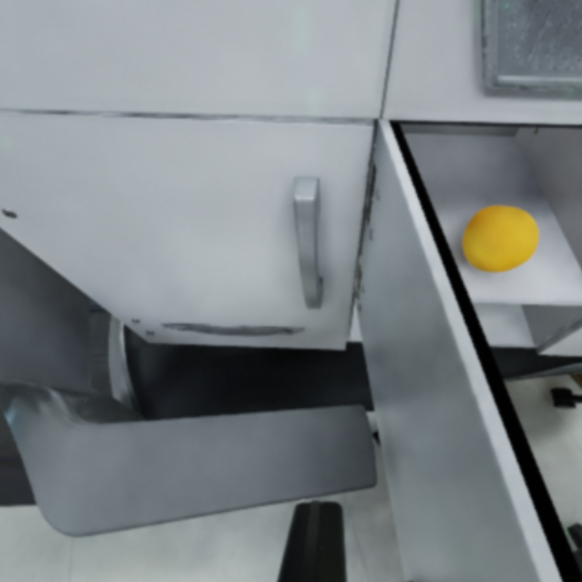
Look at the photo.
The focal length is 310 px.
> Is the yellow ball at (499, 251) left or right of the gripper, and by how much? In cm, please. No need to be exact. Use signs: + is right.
15
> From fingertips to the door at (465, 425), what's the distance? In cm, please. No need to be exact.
5
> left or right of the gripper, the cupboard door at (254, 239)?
left
